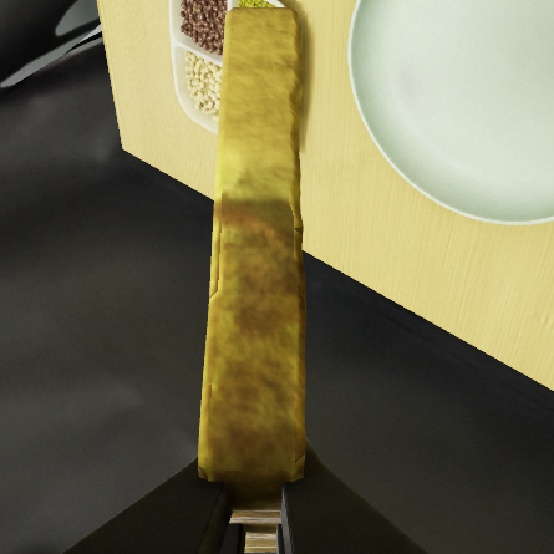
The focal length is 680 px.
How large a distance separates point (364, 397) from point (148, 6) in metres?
0.450

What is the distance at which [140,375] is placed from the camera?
0.728 meters

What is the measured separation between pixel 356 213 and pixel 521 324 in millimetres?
170

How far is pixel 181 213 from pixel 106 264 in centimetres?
11.7

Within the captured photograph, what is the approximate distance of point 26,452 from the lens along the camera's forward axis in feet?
2.302

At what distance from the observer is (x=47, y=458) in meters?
0.698

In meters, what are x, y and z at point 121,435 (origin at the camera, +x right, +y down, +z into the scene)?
(-0.156, 0.156, 0.704)

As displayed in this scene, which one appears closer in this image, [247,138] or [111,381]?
[247,138]

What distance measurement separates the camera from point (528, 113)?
443 millimetres

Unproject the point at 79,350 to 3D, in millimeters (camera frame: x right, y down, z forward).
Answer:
(-213, 77, 746)

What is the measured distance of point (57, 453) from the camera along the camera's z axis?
70.0 centimetres

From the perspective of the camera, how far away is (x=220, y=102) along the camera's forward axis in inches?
5.60

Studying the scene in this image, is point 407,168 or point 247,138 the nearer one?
point 247,138

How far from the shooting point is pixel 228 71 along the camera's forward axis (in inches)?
5.65

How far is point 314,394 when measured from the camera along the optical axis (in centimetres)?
70.0

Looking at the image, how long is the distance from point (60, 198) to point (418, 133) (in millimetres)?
530

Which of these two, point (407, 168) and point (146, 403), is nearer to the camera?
point (407, 168)
